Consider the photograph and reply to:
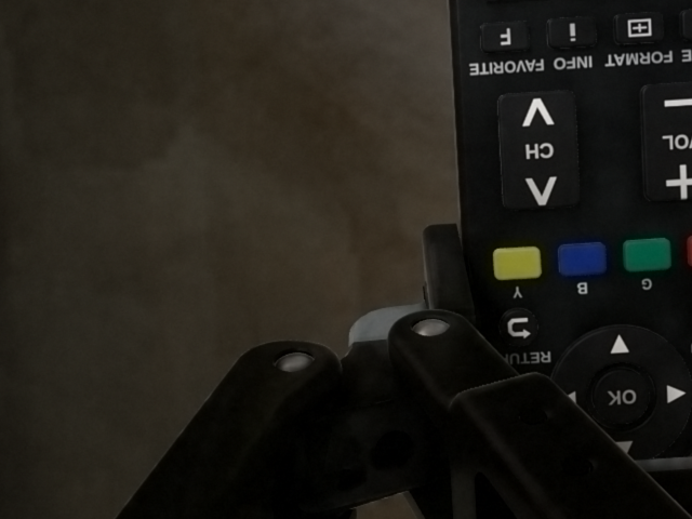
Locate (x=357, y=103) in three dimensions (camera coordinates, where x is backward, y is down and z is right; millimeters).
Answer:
(-356, -63, 5)

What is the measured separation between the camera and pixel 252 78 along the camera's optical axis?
1.172 feet

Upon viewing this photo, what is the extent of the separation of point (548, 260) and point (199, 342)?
0.811 ft

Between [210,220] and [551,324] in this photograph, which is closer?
[551,324]

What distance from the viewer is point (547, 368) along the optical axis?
5.87 inches

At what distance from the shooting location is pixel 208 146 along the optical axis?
362mm

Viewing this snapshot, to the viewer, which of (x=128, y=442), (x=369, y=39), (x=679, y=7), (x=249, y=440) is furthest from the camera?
(x=128, y=442)

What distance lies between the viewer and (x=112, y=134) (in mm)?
363

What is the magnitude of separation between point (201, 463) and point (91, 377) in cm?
29.3

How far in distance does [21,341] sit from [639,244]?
0.296 metres

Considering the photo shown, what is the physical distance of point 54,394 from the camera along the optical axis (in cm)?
37.9

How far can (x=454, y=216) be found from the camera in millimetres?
360

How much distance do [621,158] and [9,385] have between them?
30.6 centimetres

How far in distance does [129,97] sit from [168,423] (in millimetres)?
133

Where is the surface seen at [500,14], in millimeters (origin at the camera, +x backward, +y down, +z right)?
(-140, -39, 25)

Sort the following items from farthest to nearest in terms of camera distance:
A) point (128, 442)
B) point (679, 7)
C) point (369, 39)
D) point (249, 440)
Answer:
1. point (128, 442)
2. point (369, 39)
3. point (679, 7)
4. point (249, 440)

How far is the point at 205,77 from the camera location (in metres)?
0.358

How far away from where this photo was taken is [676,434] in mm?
148

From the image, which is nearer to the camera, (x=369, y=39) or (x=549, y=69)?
(x=549, y=69)

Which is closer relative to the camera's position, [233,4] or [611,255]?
[611,255]

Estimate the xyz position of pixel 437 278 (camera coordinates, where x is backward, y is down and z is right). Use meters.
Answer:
(-0.140, 0.003, 0.014)

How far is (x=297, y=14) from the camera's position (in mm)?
353
